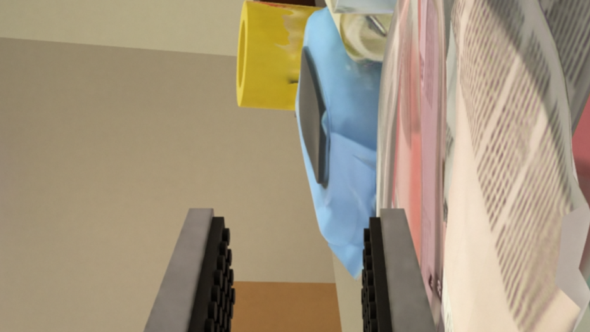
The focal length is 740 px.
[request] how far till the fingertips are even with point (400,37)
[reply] 214 mm
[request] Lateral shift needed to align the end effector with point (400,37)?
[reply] 40 mm to the right
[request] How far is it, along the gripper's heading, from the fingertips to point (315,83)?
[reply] 394 mm
